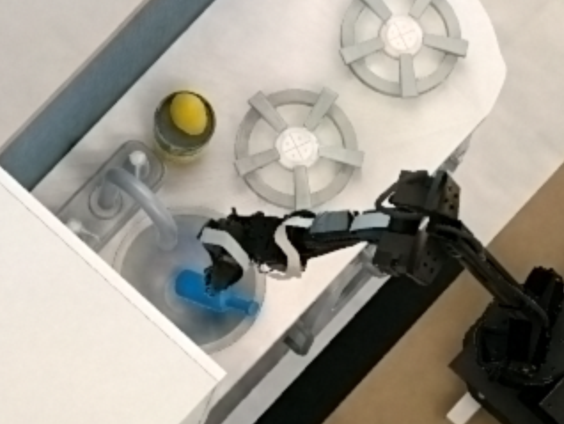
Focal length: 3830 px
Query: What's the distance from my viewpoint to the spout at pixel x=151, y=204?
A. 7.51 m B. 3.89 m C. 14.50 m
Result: B
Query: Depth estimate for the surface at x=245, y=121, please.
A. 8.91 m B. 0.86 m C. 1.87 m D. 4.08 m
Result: D
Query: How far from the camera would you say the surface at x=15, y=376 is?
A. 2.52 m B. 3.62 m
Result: B
